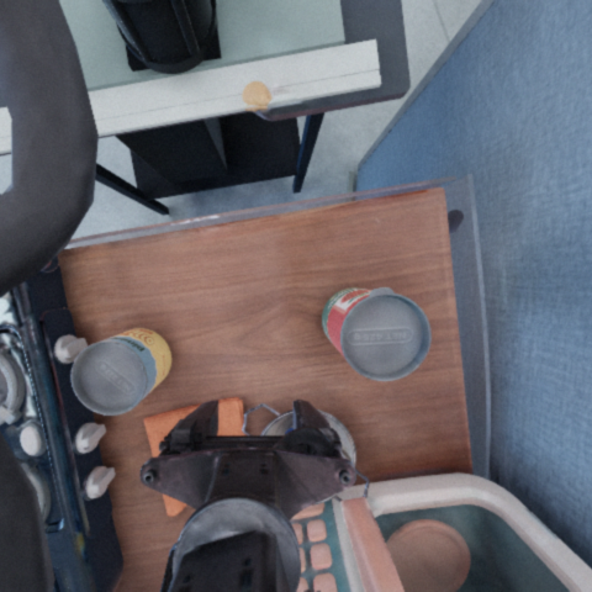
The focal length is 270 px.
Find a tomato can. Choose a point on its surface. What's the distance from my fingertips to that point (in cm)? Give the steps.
Where the fingertips would meet: pixel (255, 417), depth: about 19.2 cm
Tomato can: pixel (385, 339), depth: about 20.1 cm
Ahead = object depth - fingertip depth = 20.1 - 19.2 = 0.9 cm
Right of the fingertips: about 9.7 cm
Down from the fingertips: about -5.3 cm
Distance = sqrt(ahead^2 + right^2 + down^2) = sqrt(0.9^2 + 9.7^2 + (-5.3)^2) = 11.1 cm
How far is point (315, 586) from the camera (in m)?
0.201
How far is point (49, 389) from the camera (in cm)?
24.4
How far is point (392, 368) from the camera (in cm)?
20.2
